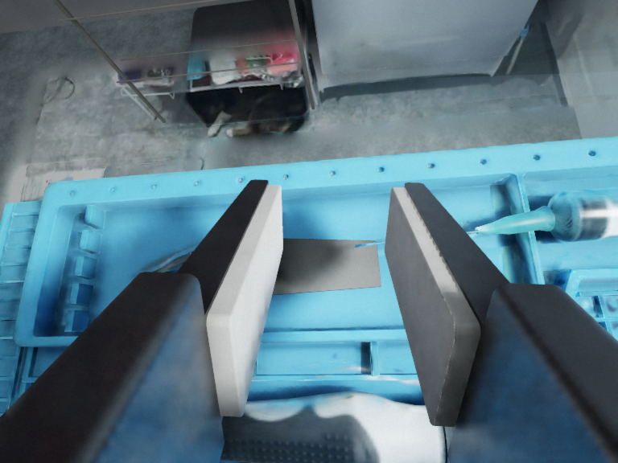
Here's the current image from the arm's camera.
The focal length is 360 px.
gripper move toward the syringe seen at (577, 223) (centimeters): 6.4 right, then 0.4 down, then 0.9 forward
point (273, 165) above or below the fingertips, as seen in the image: above
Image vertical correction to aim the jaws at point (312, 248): down
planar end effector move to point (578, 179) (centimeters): 7.5 right, then 0.1 up
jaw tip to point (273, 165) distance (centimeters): 4.0
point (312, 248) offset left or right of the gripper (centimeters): 0.6 left
